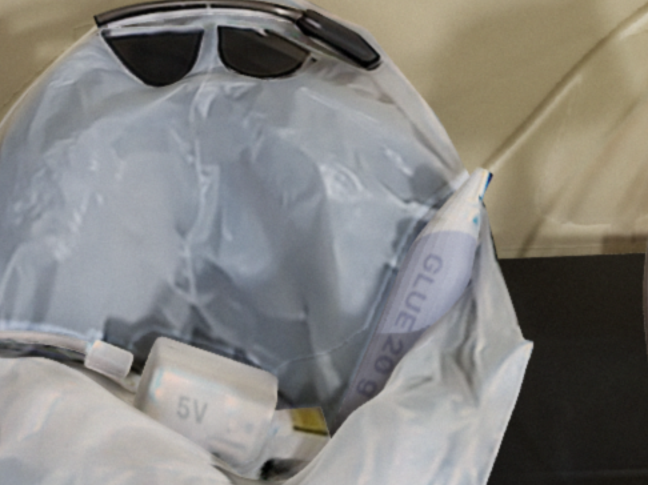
Relative to the camera, the surface at [567, 371] sits at a depth of 42.9cm.
The camera's distance to the black sunglasses located at [172, 61] comes out to 40.6cm.
The glue tube located at [416, 279] is at a depth of 38.0cm.
